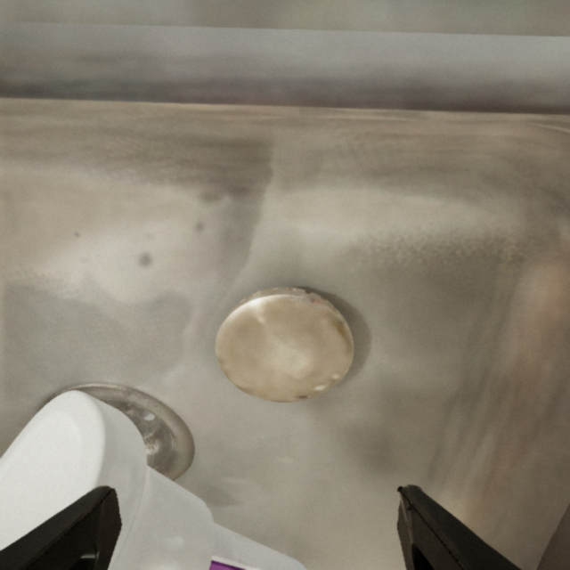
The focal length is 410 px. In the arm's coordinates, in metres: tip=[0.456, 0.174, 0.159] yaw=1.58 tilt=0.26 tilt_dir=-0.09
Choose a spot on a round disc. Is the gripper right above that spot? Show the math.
Round disc: at (279, 363)
Going straight down, the gripper lands at: (272, 346)
Error right in the image ≈ 0.003 m
Error up in the image ≈ -0.008 m
Image right, in the arm's axes = (cos(yaw), sin(yaw)) = (cos(1.58), sin(1.58)) = (-0.009, 1.000)
Image up, in the arm's axes = (-sin(yaw), cos(yaw)) = (-1.000, -0.009)
Move = error right × image right + error up × image up = 0.003 × (-0.009, 1.000) + (-0.008) × (-1.000, -0.009) = (0.008, 0.003) m
Target = tip + move = (0.456, 0.174) + (0.008, 0.003) = (0.464, 0.177) m
Distance to move = √(0.008² + 0.003²) = 0.009 m
Lined up (within 0.02 m)? 0.009 < 0.02, so yes
